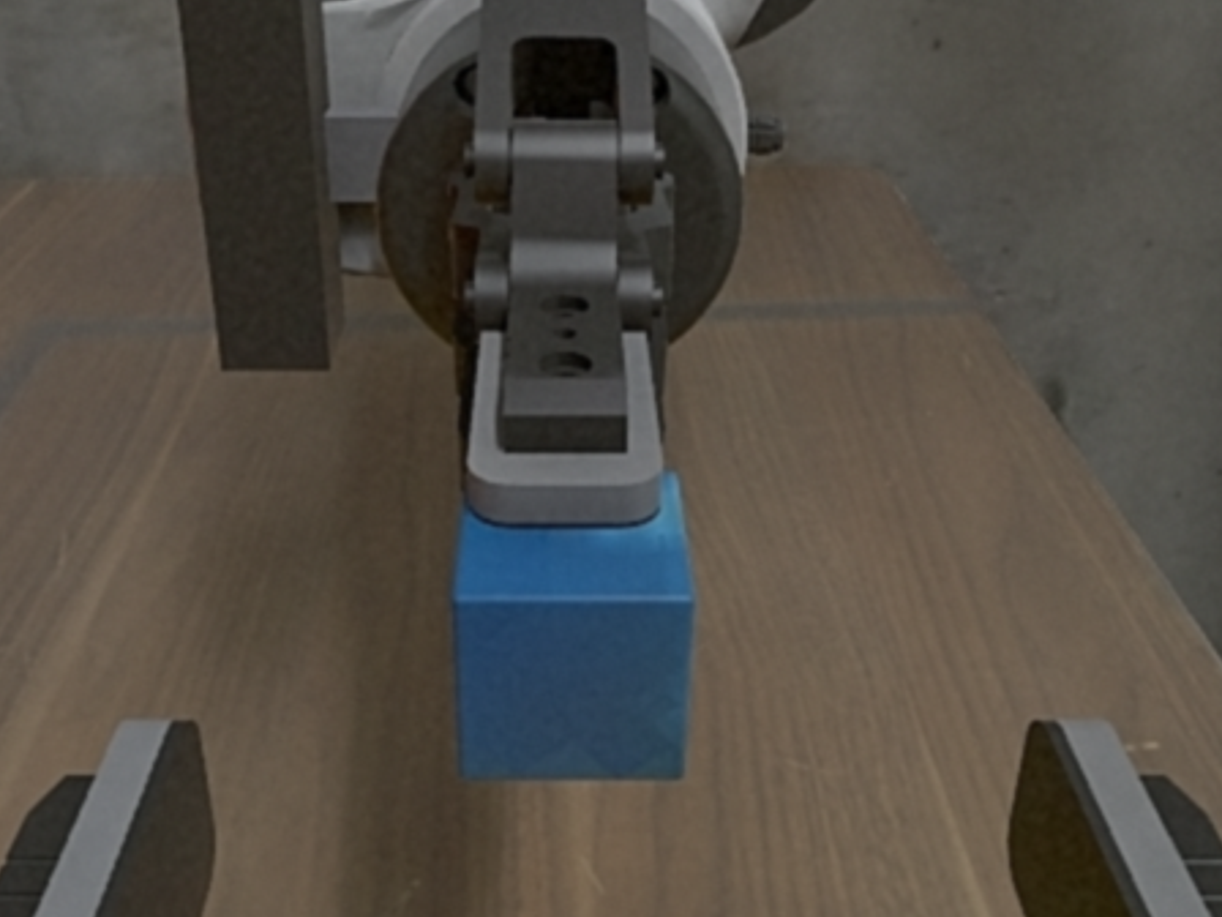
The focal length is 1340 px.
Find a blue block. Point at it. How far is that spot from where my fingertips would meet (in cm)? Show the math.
Where the fingertips would meet: at (611, 744), depth ≈ 14.6 cm
Blue block: at (615, 623), depth ≈ 13.9 cm
Ahead = object depth - fingertip depth = 13.9 - 14.6 = -0.7 cm
Right of the fingertips ≈ 0.0 cm
Down from the fingertips ≈ -1.5 cm
Straight-line distance = sqrt(ahead^2 + right^2 + down^2) = sqrt((-0.7)^2 + 0.0^2 + (-1.5)^2) = 1.7 cm
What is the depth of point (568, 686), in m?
0.143
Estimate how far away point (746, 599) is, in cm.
48.5
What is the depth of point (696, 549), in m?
0.512
